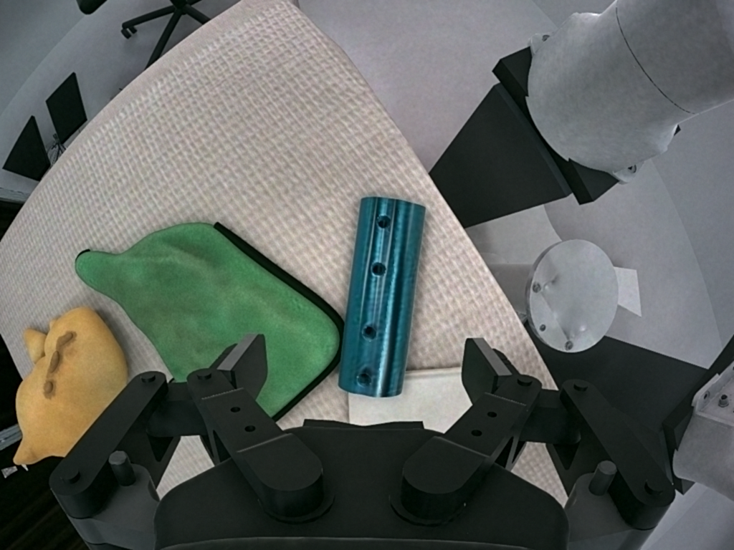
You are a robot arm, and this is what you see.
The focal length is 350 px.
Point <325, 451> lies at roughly 7 centimetres from the camera.
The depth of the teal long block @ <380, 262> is 30 centimetres.
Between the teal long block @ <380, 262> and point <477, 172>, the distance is 29 centimetres.
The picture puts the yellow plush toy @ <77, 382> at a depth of 25 centimetres.
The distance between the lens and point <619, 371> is 51 centimetres.
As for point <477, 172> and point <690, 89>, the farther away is point <477, 172>.
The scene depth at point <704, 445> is 27 centimetres.
